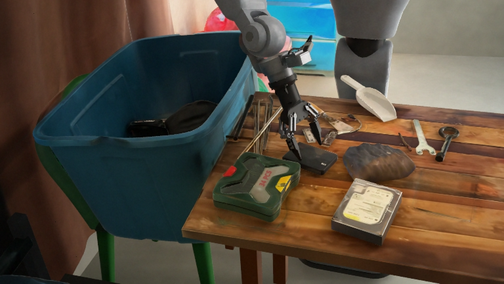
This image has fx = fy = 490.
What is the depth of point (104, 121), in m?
1.540
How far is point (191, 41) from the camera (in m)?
1.693
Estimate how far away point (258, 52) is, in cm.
110.6
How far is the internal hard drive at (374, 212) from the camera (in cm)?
97.1
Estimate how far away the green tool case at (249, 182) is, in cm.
109.7
